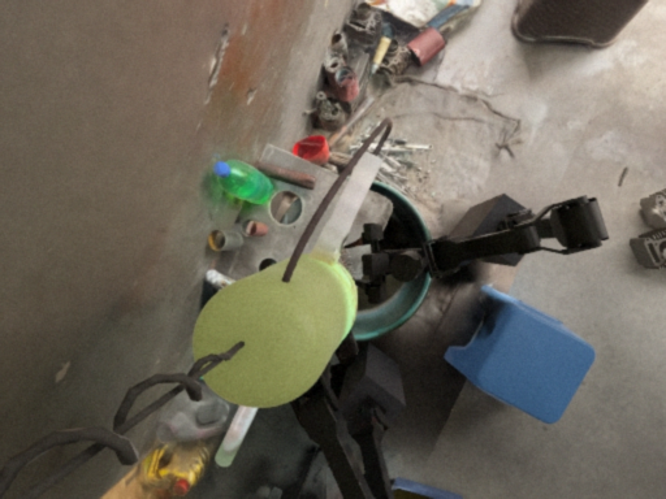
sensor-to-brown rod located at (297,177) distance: 98.3 cm
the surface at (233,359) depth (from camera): 26.7 cm
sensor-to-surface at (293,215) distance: 112.0 cm
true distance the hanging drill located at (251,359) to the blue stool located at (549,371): 103.8 cm
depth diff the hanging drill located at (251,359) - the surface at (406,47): -103.5 cm
